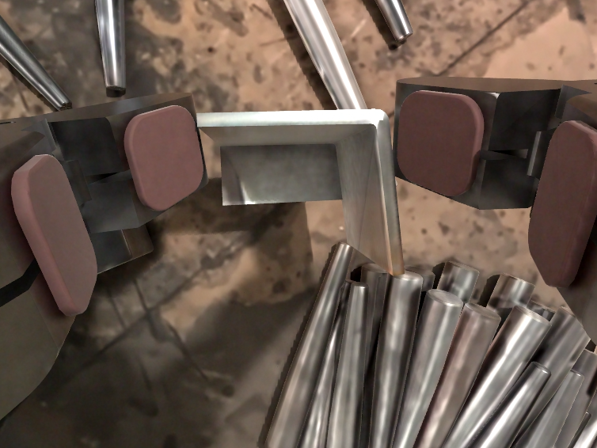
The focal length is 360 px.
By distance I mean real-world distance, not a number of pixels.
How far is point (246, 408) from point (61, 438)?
13.4 centimetres

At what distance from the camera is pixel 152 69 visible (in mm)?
239

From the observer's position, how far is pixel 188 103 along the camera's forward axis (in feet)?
0.411

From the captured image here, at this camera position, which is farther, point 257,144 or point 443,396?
point 443,396

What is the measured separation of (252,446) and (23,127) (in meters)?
0.265

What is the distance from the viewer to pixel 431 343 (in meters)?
0.221

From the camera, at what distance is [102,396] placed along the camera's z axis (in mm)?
259

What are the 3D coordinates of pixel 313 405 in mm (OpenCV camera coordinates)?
(10, 125, 251)

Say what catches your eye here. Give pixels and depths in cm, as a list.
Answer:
- tapered steel bar (436, 312): 21.7 cm
- steel angle bracket (262, 168): 19.8 cm
- tapered metal pin (37, 74): 22.4 cm

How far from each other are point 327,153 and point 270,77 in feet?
0.263

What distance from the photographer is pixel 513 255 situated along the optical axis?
0.264 metres

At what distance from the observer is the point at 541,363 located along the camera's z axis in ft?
0.756

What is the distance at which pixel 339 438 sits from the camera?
0.240 m

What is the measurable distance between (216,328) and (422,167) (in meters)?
0.194

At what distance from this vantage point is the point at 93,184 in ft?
0.338

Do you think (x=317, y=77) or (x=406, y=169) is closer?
(x=406, y=169)

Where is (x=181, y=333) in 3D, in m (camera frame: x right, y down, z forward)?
(-0.083, 0.078, 0.258)
